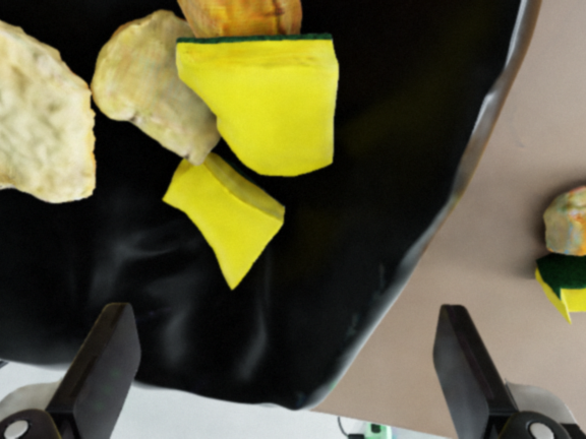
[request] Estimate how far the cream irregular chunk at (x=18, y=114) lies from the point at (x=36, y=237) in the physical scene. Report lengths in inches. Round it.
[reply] 3 in.
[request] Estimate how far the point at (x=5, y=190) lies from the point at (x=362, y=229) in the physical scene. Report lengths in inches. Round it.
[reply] 7 in.
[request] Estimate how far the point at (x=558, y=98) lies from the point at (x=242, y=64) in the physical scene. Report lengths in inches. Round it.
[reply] 8 in.
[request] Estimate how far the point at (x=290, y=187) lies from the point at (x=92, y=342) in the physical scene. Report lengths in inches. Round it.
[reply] 6 in.
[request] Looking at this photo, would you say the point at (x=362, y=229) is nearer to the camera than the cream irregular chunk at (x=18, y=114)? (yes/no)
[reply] No.
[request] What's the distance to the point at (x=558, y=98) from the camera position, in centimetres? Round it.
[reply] 27 cm.
